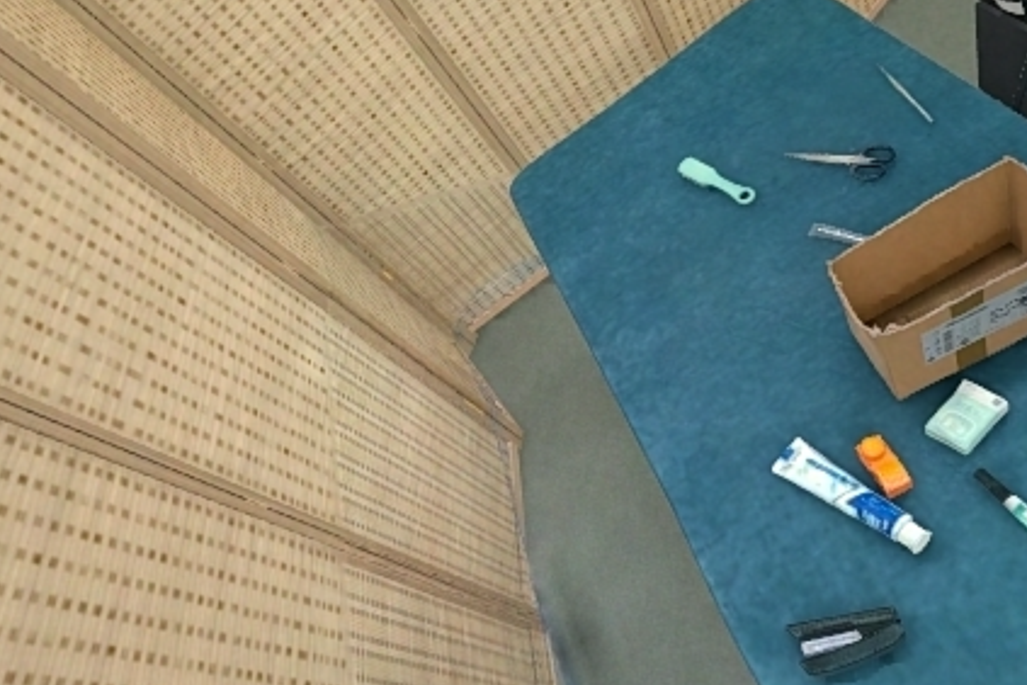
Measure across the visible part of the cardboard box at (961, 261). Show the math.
Real span ≈ 20.1 cm
Endpoints: (927, 202), (1009, 344)
Span in the image = sqrt((1009 - 927)^2 + (344 - 202)^2) = 164 px
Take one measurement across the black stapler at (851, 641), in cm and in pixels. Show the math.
Real span ≈ 10.9 cm
Endpoints: (803, 651), (905, 631)
Span in the image = sqrt((905 - 803)^2 + (651 - 631)^2) = 104 px
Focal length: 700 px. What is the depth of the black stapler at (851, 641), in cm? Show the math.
Distance from the camera = focal length * real span / span in the image = 700 * 10.9 / 104 = 73.4 cm
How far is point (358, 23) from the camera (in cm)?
161.8
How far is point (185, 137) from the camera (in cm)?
143.3
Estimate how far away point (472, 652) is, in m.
1.488
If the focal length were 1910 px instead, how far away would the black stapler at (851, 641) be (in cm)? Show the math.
Distance from the camera = focal length * real span / span in the image = 1910 * 10.9 / 104 = 200.2 cm
